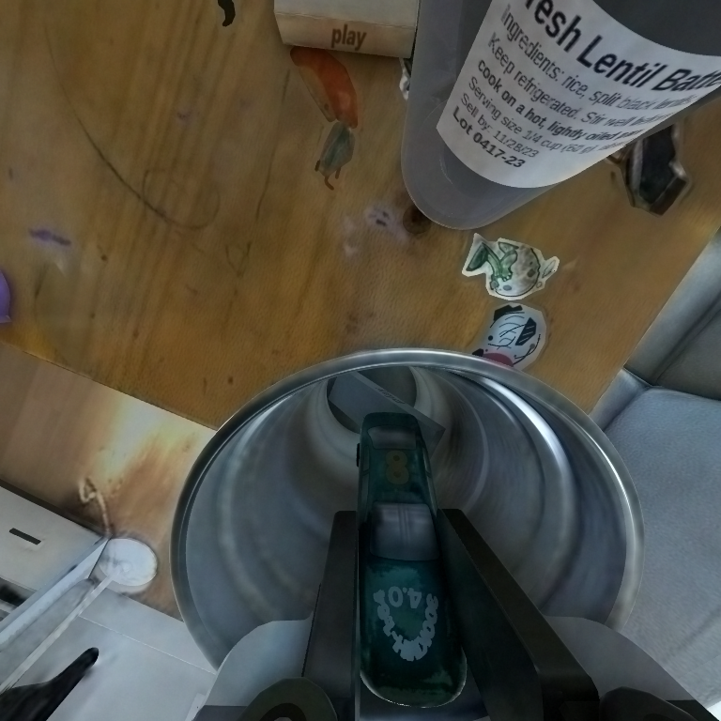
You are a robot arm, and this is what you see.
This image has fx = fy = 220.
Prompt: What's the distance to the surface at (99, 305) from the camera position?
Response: 15.5 centimeters

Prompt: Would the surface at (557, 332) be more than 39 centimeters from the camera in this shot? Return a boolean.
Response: false

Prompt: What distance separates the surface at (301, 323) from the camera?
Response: 15.8 centimeters

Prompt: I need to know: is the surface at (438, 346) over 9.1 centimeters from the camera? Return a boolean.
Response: true

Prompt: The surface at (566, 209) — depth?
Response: 14.6 centimeters

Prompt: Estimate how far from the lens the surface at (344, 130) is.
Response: 13.7 centimeters

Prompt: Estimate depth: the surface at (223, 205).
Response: 14.4 centimeters

